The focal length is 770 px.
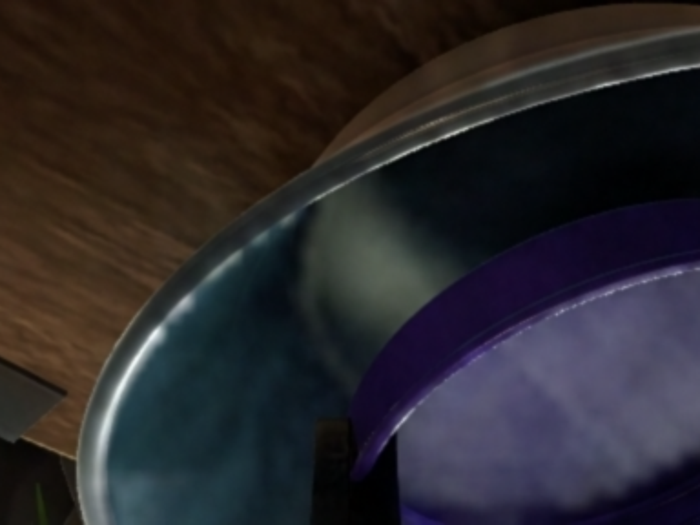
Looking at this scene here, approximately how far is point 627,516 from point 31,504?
4.297ft

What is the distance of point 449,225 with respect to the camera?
153 millimetres

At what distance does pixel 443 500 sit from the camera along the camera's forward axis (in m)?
0.147

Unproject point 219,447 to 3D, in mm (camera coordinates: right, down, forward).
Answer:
(-24, 35, 145)

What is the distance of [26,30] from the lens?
0.131m

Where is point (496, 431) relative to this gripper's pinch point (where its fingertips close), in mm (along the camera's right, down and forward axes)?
(24, -2, 6)

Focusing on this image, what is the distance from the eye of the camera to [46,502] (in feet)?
4.283

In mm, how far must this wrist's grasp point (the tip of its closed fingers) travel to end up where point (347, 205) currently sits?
48

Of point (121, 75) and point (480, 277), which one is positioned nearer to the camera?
point (480, 277)

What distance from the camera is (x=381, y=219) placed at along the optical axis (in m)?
0.153

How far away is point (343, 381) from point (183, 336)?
0.082 m

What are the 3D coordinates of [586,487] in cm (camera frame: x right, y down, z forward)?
(4.7, 4.5, 15.3)

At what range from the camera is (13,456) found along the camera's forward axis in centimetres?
130.2

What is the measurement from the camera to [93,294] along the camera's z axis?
0.172 metres

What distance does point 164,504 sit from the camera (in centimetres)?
13.2

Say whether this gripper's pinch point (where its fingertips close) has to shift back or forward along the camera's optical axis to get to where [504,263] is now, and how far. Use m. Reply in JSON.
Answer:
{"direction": "back", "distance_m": 0.024}

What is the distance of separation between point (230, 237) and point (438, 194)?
0.078 m

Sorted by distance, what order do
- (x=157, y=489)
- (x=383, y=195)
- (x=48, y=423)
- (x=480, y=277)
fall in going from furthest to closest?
(x=48, y=423) → (x=383, y=195) → (x=157, y=489) → (x=480, y=277)

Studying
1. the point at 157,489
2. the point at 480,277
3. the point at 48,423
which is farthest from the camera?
the point at 48,423

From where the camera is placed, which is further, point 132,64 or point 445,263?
point 445,263

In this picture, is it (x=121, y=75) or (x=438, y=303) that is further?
(x=121, y=75)

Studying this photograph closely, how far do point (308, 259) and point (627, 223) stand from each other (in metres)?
0.075

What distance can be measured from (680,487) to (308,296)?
0.087m

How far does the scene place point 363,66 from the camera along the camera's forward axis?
0.134m

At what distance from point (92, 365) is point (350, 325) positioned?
65mm

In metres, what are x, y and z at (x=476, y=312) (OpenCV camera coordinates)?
(0.017, 0.007, 0.102)

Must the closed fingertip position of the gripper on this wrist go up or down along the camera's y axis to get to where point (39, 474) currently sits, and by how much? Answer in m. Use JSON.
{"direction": "down", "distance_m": 0.331}
